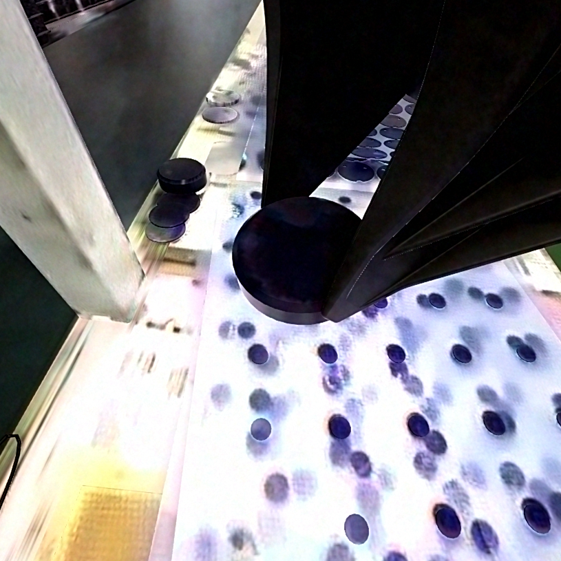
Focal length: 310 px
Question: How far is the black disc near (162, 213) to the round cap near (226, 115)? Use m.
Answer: About 0.260m apart.

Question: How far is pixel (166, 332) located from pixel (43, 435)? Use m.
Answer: Roughly 0.101m in a straight line.

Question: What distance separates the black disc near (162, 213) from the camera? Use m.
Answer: Estimated at 0.342m.

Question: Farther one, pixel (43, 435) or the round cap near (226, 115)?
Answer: The round cap near (226, 115) is more distant.

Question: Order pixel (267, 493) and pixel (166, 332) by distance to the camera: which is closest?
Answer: Pretty sure it's pixel (267, 493).

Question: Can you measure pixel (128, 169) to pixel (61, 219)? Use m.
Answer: ~0.321m

